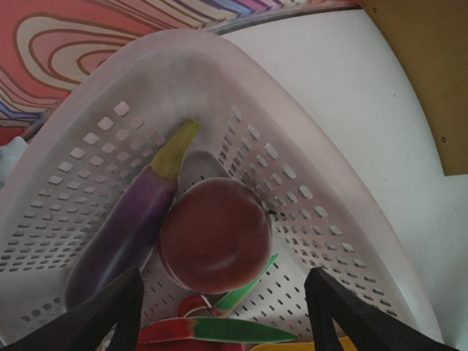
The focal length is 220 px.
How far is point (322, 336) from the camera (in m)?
0.07
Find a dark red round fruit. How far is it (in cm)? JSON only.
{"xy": [231, 222], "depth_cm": 10.7}
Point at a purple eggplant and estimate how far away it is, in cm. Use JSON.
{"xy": [153, 189], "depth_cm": 11.6}
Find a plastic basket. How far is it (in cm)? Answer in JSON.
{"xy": [205, 72], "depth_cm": 8.2}
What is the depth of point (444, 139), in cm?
15.7
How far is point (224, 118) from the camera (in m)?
0.10
